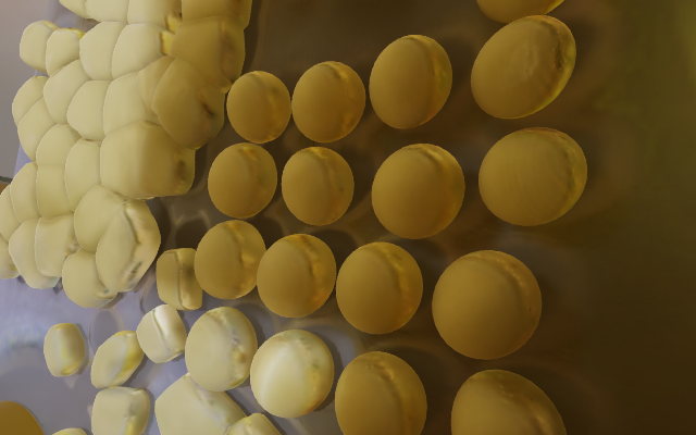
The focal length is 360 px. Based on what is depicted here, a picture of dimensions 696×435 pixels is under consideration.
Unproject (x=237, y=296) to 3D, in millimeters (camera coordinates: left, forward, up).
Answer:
(71, 233, -51)

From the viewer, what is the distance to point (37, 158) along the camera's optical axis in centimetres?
33.2

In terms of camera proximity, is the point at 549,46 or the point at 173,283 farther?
the point at 173,283

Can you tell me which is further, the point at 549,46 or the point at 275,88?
the point at 275,88

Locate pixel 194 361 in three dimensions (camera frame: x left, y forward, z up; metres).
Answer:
(0.095, 0.222, -0.089)

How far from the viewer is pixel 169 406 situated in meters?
0.239

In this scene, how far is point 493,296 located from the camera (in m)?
0.156

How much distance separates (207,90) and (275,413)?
8.50 inches

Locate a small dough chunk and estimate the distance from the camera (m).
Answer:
(165, 334), 0.249 m

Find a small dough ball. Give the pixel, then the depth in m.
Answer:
[249, 172], 0.225 m

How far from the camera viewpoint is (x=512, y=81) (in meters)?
0.166

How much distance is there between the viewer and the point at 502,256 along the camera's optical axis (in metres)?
0.166

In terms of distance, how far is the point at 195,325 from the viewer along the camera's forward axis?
9.13 inches

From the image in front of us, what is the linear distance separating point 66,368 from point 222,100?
25.5 centimetres

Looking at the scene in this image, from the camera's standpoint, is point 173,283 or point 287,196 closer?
point 287,196

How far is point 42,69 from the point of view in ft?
1.217

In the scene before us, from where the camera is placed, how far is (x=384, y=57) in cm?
19.2

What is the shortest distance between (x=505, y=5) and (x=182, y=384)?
0.292m

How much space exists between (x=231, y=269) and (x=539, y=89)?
19.1 centimetres
